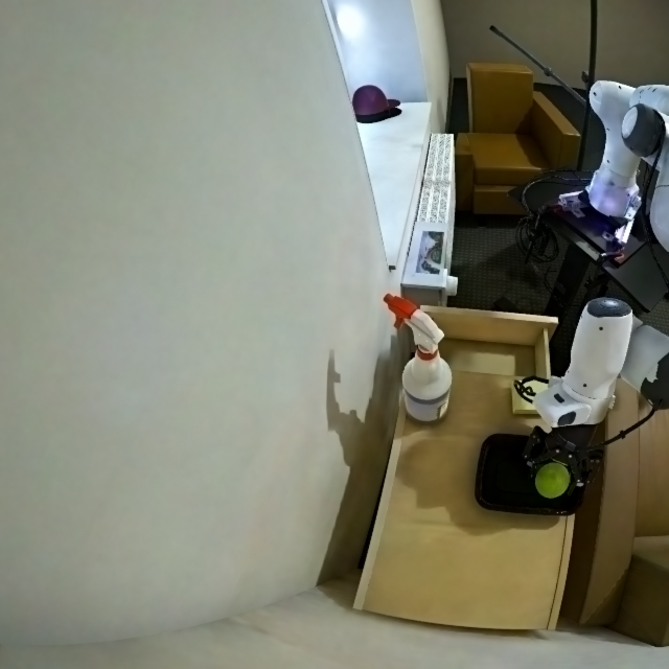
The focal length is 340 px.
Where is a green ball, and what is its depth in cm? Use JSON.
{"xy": [552, 481], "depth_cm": 48.1}
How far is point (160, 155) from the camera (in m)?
0.201
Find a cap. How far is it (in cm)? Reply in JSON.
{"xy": [363, 104], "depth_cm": 132.0}
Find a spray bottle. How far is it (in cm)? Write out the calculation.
Position in the image: (428, 409)
Opposite edges: (403, 387), (450, 387)
Size in the image = 450 - 403 = 47 px
Physical size ~ 8.0 cm
Distance from the camera = focal length * physical size / size in the image = 340 * 8.0 / 47 = 57.9 cm
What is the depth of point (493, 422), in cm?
63.1
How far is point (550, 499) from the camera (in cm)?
51.4
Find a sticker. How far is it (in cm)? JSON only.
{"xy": [432, 259], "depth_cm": 106.2}
